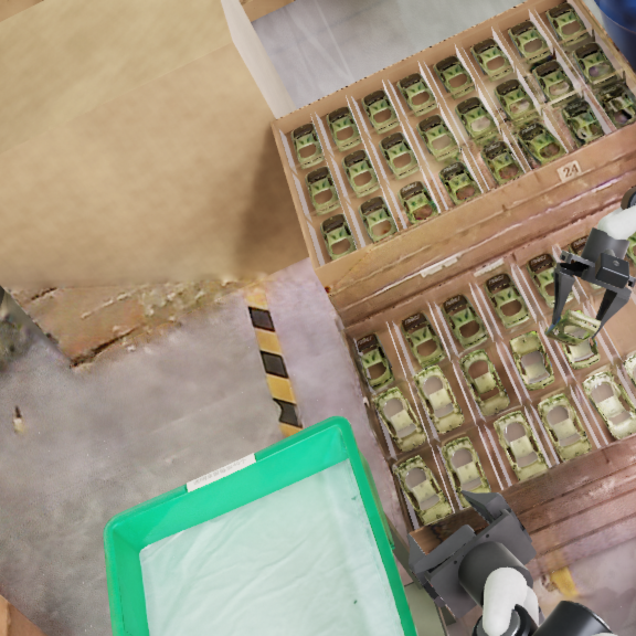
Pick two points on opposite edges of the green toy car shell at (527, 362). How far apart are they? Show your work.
Actual size: about 5.4 cm
Opposite edges: (516, 366), (547, 356)
Size in the image = sqrt((547 - 516)^2 + (366 - 356)^2) = 33 px
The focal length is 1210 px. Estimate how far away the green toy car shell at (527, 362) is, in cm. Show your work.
Distance = focal length * actual size / size in the image = 1210 * 5.4 / 33 = 198.0 cm
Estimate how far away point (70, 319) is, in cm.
265.6
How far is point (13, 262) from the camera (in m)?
2.511
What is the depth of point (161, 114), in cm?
234.6
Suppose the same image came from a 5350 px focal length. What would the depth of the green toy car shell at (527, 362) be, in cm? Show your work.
Distance = focal length * actual size / size in the image = 5350 * 5.4 / 33 = 875.5 cm
